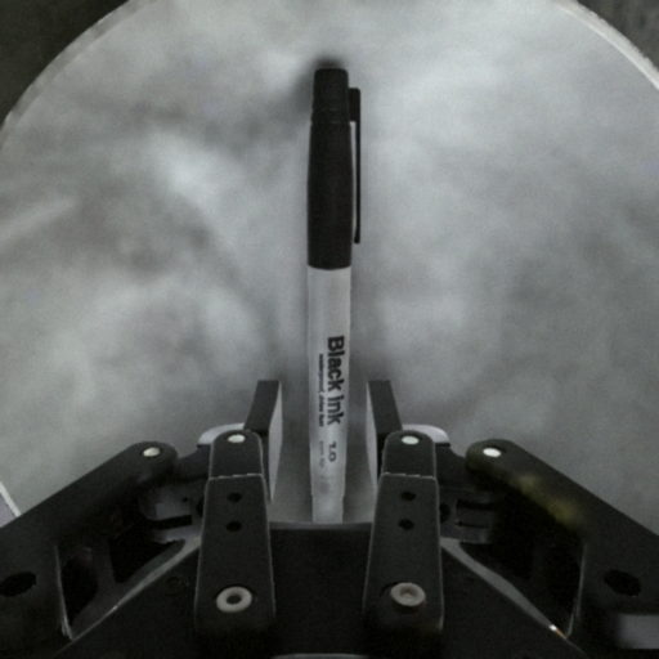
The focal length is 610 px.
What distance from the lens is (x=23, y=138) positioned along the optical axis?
11.9 centimetres

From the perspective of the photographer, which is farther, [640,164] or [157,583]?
[640,164]

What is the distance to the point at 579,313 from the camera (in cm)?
17.5

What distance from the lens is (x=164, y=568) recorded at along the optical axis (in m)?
0.170

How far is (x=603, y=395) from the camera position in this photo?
0.559 ft

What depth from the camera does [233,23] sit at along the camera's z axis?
12.9cm

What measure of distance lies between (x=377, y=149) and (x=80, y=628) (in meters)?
0.140

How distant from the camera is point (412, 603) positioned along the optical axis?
88 mm

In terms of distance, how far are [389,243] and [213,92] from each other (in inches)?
2.66

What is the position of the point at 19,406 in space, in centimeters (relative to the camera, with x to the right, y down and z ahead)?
(-7.6, 1.9, 15.0)

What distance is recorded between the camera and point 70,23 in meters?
0.171

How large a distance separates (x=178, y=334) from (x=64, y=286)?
4.1 centimetres

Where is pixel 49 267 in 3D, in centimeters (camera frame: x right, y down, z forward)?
(-7.1, -1.6, 15.4)

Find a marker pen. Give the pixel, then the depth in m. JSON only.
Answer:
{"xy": [324, 373], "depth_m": 0.173}

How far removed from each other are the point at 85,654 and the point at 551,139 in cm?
14.7

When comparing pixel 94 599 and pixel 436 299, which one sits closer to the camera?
pixel 94 599

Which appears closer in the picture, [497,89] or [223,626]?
[223,626]

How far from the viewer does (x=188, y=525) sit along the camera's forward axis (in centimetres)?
14.1
